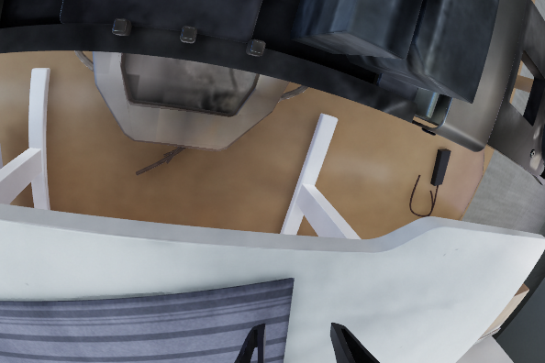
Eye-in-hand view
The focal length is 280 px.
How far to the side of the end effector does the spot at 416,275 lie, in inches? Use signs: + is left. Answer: -3.9
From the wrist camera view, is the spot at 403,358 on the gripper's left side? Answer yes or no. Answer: no
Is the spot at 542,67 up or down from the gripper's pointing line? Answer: up
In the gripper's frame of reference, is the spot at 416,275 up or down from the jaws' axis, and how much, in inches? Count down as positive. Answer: -0.4
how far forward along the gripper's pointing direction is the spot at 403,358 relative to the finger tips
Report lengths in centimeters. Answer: 13.2
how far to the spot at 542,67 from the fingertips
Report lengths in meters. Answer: 0.284
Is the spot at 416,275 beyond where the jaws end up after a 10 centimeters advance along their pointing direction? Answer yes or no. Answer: no
